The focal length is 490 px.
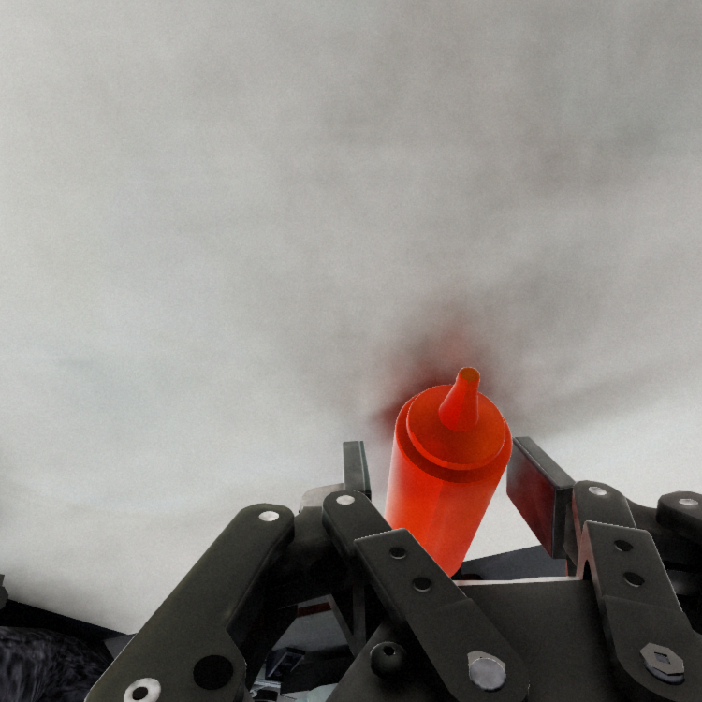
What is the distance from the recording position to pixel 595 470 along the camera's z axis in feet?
0.677

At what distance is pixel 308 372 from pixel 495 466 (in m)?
0.062

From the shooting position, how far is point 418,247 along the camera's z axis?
121mm

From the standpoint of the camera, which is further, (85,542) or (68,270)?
(85,542)

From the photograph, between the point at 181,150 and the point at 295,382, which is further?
the point at 295,382

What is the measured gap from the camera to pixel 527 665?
0.252ft

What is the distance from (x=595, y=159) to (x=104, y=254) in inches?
4.51

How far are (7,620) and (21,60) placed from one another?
0.363 m

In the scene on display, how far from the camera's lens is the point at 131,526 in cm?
22.9

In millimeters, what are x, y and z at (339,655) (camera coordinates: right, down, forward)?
(-13, 337, 548)

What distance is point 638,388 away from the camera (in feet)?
0.546

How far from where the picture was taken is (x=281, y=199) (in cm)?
11.0

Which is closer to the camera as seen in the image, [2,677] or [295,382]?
[295,382]

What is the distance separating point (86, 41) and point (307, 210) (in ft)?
0.164

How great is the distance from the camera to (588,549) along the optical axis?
9.9 cm

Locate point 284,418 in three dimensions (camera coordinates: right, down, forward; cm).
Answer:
(-2.3, 2.4, 17.1)

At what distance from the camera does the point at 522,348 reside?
149 mm
